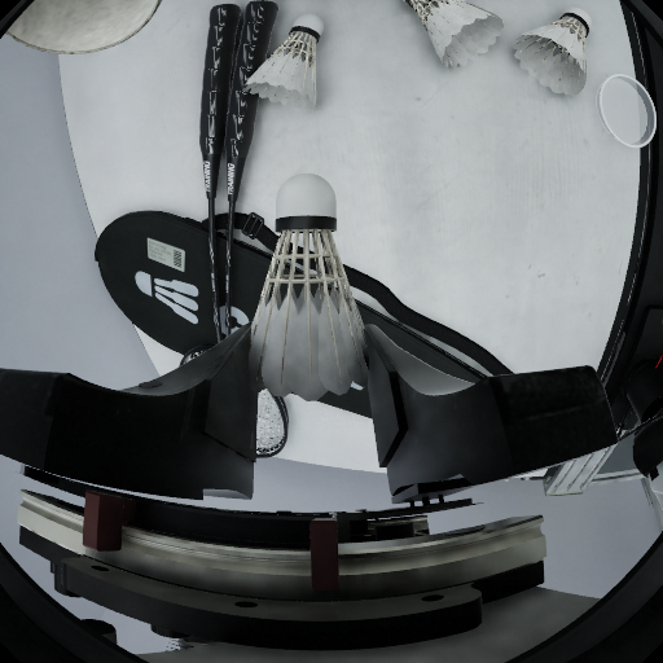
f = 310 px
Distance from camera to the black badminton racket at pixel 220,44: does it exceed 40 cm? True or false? false
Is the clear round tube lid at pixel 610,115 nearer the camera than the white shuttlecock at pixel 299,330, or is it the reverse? white shuttlecock
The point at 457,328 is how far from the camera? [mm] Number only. 319
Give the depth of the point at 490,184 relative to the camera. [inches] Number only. 9.1
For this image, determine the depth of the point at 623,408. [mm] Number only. 283
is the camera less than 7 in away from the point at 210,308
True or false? false
